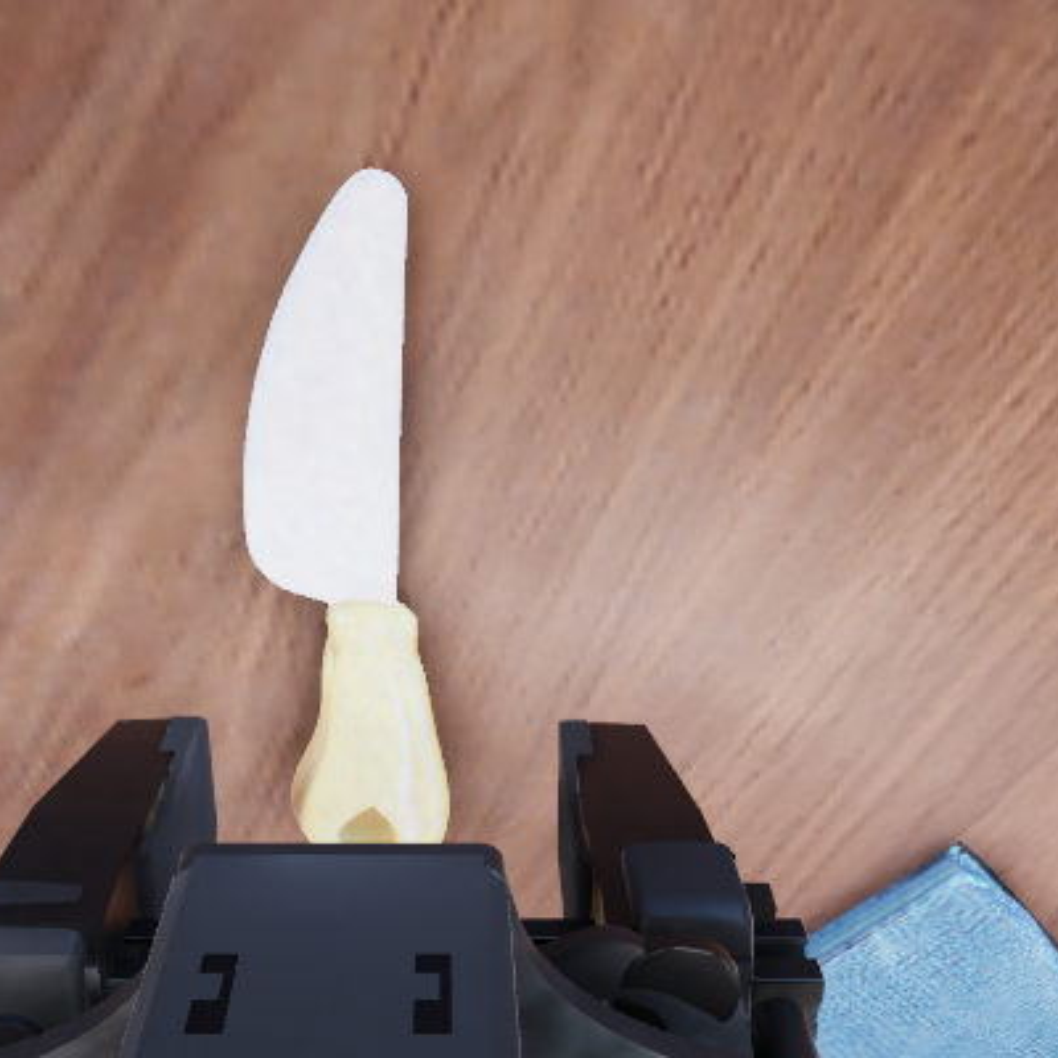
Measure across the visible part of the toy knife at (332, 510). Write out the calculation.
True span ≈ 2.6 cm
Endpoints: (246, 517), (399, 506)
Apparent span = √((399 - 246)² + (517 - 506)²) = 153 px
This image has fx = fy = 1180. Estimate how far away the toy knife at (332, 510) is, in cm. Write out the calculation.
Distance from the camera = focal length × true span / apparent span = 1180 × 2.6 / 153 = 20.1 cm
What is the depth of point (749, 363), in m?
0.194
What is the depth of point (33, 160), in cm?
18.0
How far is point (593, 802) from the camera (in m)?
0.143
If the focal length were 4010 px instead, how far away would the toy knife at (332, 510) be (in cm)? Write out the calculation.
Distance from the camera = focal length × true span / apparent span = 4010 × 2.6 / 153 = 68.1 cm
